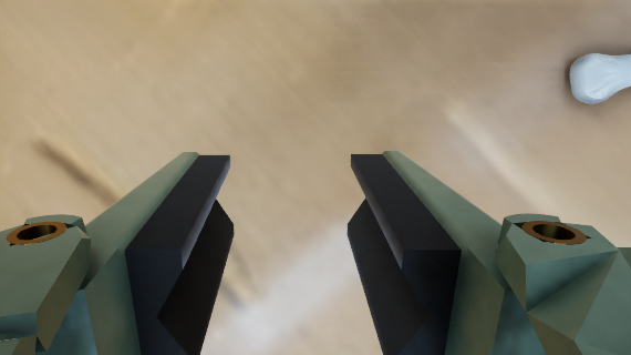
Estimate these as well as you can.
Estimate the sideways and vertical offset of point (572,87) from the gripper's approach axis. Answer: Right by 113 mm, up by 19 mm
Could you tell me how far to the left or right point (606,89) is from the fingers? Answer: Right by 122 mm
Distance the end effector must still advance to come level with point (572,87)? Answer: 77 mm
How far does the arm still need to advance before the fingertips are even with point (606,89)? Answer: 70 mm
